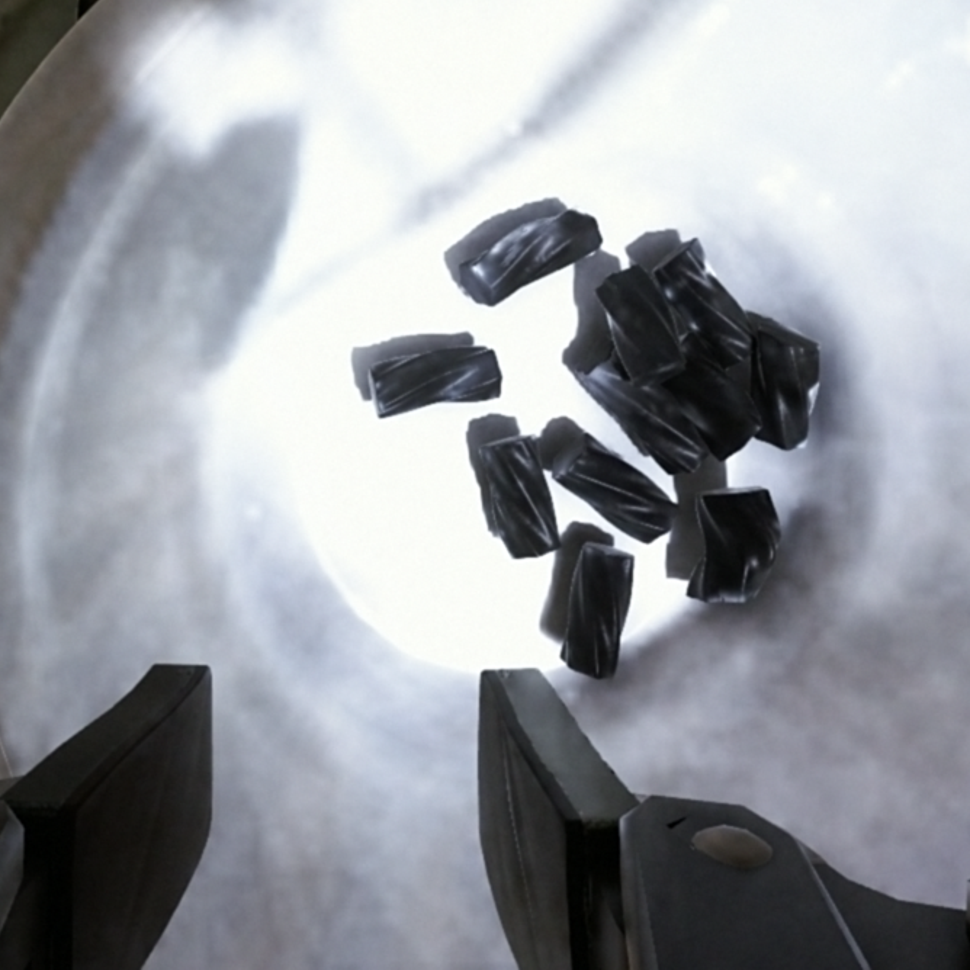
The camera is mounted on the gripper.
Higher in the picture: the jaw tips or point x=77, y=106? Point x=77, y=106 is higher in the picture.
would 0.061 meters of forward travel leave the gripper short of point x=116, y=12 No
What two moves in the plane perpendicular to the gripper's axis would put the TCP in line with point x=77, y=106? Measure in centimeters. Move 4.6 centimeters left and 9.1 centimeters up.
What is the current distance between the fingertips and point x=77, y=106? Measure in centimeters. I estimate 10.6 centimeters.
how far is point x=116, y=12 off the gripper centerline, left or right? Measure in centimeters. Close to 4.0 centimeters left.
